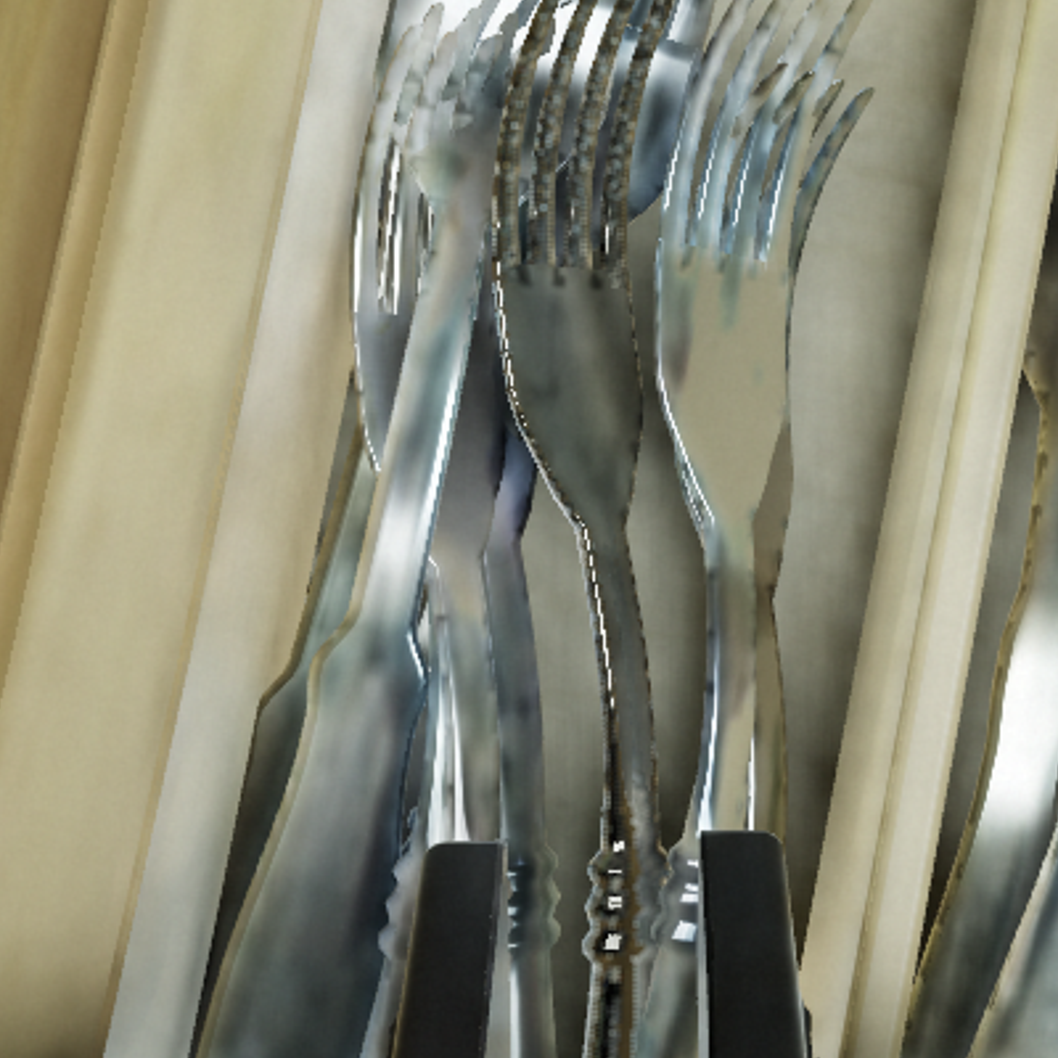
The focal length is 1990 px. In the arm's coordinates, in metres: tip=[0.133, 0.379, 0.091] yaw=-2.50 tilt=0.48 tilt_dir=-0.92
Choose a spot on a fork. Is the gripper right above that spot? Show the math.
Fork: at (554, 345)
Going straight down, the gripper lands at: (612, 894)
Gap right in the picture ≈ -0.006 m
Gap up in the picture ≈ 0.053 m
Picture right, in the arm's axes = (cos(yaw), sin(yaw)) = (cos(-2.50), sin(-2.50)) = (-0.801, -0.598)
Picture up, in the arm's axes = (-sin(yaw), cos(yaw)) = (0.598, -0.801)
Move = gap right × picture right + gap up × picture up = -0.006 × (-0.801, -0.598) + 0.053 × (0.598, -0.801) = (0.036, -0.039) m
Goal = tip + move = (0.133, 0.379) + (0.036, -0.039) = (0.169, 0.340) m
Length of the move = √(0.036² + (-0.039)²) = 0.053 m
Lined up (within 0.02 m)? 0.053 ≥ 0.02, so no
